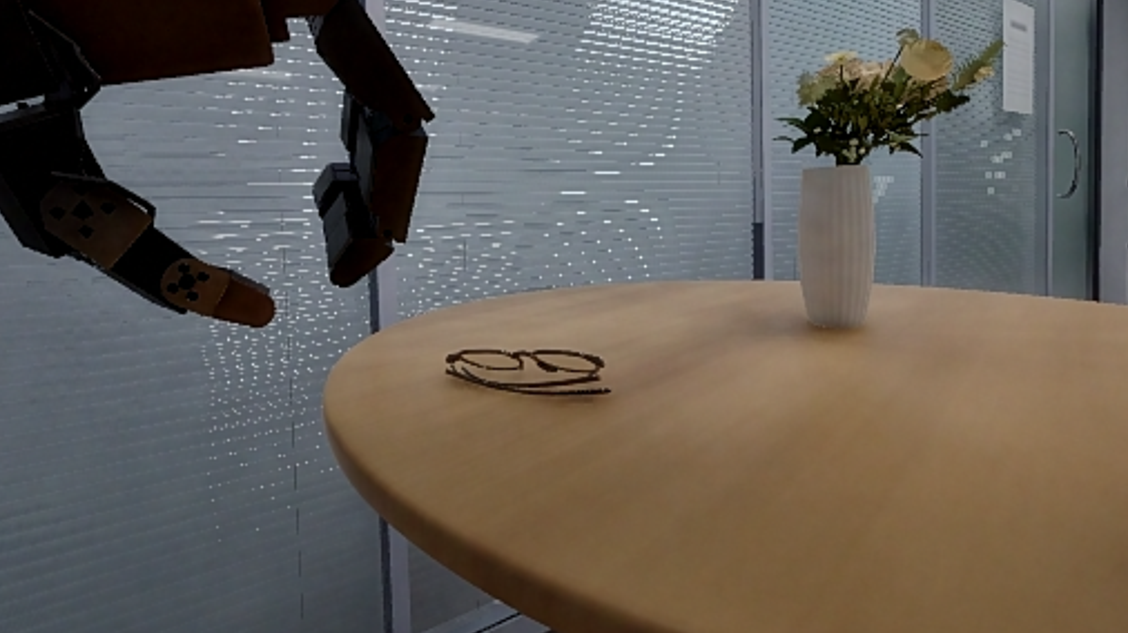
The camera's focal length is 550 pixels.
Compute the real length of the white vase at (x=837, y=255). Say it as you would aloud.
nineteen centimetres

